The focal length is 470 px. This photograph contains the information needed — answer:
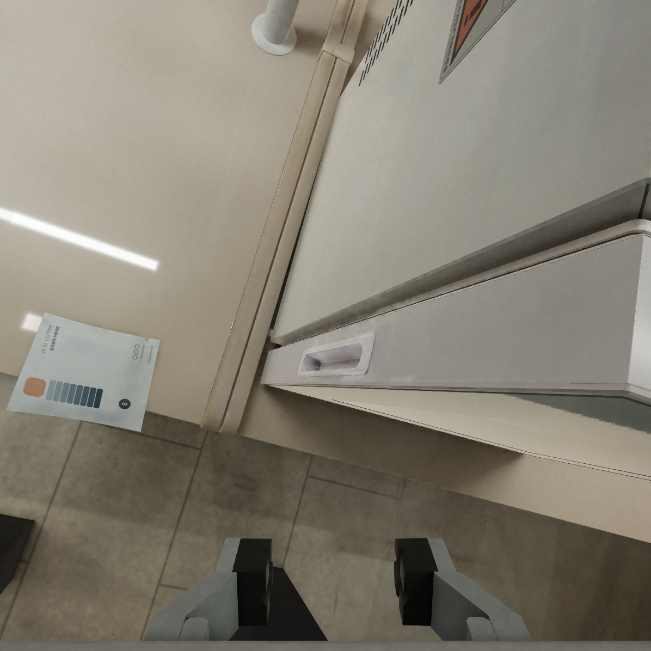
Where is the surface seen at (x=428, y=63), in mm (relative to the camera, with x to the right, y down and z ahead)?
(64, -164, 292)

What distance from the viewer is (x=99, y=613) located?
1.219m

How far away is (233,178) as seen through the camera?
0.553m

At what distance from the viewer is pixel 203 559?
4.302 feet

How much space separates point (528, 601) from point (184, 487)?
1.218 m

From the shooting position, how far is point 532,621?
5.280 ft

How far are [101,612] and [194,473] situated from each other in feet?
1.303

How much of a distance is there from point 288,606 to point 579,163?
1.212 meters

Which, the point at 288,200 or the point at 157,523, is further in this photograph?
the point at 157,523

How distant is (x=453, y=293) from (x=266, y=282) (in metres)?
0.368

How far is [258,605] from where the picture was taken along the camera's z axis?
0.135m

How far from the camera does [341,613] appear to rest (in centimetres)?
141.3

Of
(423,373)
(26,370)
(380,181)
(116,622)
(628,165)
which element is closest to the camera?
(628,165)

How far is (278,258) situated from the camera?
533 millimetres

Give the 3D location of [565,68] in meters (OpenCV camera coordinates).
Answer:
(0.079, -0.085, 0.155)

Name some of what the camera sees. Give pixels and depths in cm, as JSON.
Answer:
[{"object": "white packet", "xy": [86, 379], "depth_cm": 47.4}]

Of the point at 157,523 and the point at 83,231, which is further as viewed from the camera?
the point at 157,523

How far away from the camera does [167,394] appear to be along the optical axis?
502mm
